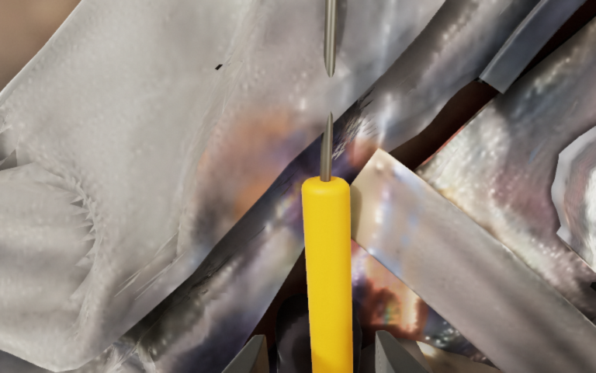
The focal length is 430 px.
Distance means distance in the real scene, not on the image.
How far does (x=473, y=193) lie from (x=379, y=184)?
0.160ft

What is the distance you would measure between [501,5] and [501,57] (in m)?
0.01

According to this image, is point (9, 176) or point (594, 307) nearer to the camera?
point (9, 176)

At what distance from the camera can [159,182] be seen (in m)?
0.09

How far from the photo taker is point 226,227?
95 mm

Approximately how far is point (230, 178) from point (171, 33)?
0.108 feet

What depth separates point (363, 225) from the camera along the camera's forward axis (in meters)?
0.10

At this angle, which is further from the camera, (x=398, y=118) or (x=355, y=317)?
(x=355, y=317)

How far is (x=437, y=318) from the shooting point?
149 millimetres

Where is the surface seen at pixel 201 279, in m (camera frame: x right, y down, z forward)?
(-0.025, 0.024, 0.110)

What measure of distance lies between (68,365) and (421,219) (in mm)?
86

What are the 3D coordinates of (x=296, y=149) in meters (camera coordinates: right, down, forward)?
(0.000, -0.008, 0.094)

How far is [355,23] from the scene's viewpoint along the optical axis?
3.59 inches

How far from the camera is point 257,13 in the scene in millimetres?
90

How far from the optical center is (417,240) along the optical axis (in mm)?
101

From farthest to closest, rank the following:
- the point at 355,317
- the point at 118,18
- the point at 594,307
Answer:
the point at 594,307 > the point at 355,317 > the point at 118,18

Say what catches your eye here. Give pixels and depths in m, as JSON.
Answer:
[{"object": "yellow handled awl", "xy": [334, 320], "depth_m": 0.108}]

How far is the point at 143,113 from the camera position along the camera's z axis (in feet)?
0.29
